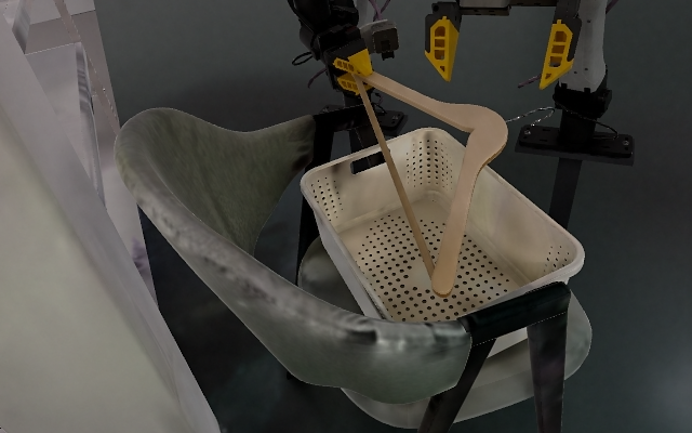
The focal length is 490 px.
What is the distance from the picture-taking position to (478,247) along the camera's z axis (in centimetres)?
79.8

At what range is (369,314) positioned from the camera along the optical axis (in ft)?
2.227

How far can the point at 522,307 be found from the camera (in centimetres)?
48.1

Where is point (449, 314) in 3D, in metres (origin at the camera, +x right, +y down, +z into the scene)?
(0.150, 0.142, 0.711)

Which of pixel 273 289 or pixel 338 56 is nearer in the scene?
pixel 273 289

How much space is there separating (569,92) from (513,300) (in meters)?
0.523

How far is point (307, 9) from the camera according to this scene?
0.806 m

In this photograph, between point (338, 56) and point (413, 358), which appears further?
point (338, 56)

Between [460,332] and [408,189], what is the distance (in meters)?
0.447

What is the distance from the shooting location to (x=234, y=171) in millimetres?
705

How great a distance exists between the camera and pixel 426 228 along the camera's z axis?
846mm

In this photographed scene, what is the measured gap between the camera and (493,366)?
644 mm

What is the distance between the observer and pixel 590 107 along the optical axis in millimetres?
854

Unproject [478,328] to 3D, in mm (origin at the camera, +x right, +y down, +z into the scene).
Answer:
(127, 107, 471)

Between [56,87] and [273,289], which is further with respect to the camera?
[56,87]

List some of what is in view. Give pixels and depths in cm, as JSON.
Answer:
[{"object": "light wooden clothes hanger", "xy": [480, 151], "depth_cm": 60.1}, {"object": "grey upholstered chair", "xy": [169, 180], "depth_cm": 54.1}]

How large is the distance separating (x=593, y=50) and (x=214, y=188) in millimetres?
616

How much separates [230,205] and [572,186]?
699 millimetres
